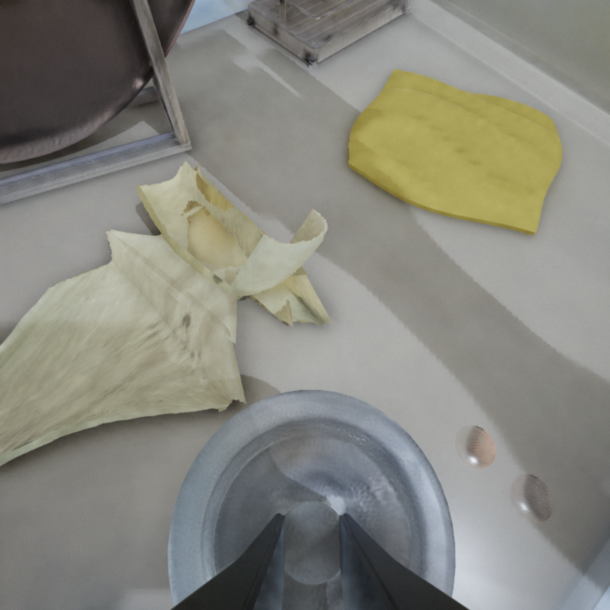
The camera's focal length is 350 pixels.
In this image, how far are the gripper's fingertips from the pale yellow towel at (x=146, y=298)?
around 0.176m

How far apart are the jaw tips and the yellow cleaning cloth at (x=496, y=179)?
around 0.277m

